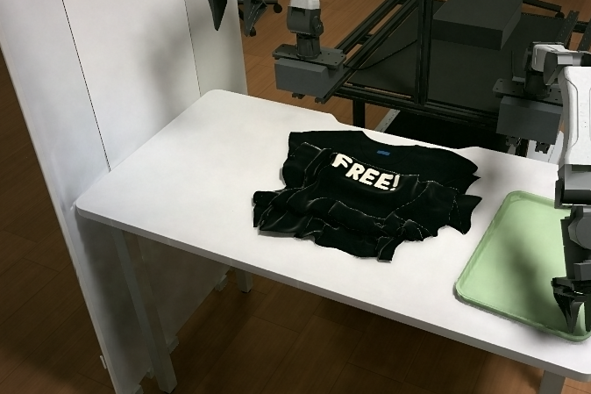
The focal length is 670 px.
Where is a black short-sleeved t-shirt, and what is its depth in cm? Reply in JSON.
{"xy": [368, 198], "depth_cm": 151.8}
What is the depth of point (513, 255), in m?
1.373
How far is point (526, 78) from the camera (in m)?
1.575
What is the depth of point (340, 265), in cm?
136.8
